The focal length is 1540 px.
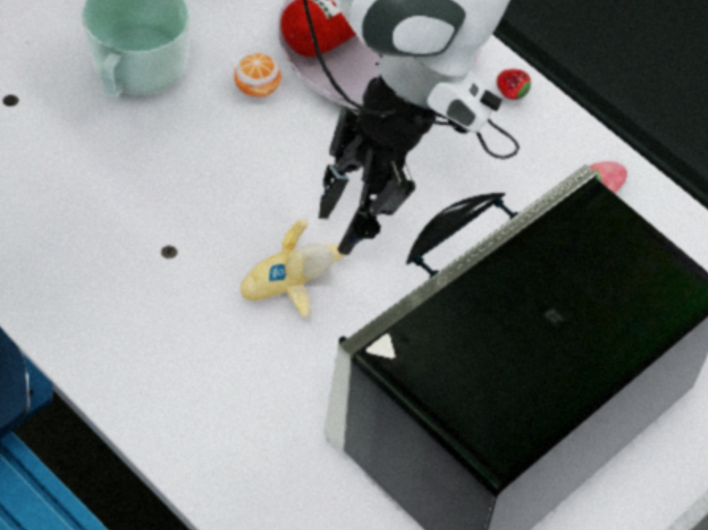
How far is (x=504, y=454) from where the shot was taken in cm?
146.7

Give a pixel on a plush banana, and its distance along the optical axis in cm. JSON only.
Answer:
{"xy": [292, 274], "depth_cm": 177.0}

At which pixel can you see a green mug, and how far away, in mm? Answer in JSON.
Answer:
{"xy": [125, 35], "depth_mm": 2040}

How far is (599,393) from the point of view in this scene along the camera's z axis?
1.514 meters

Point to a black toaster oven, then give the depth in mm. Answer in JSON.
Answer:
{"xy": [559, 307], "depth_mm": 1573}

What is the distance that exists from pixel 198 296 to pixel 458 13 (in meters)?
0.472

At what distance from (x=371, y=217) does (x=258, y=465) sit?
0.308 meters

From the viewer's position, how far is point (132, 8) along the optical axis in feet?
6.627

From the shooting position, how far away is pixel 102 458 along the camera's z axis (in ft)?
7.656

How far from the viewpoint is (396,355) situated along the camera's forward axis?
1.529 metres

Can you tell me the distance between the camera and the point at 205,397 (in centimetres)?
173.0

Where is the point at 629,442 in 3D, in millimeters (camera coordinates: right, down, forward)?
(309, 199, 1699)

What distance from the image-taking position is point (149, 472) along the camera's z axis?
1.672 m

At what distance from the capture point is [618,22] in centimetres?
272.3

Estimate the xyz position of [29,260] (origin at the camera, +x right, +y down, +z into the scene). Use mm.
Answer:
(-372, -4, 1829)
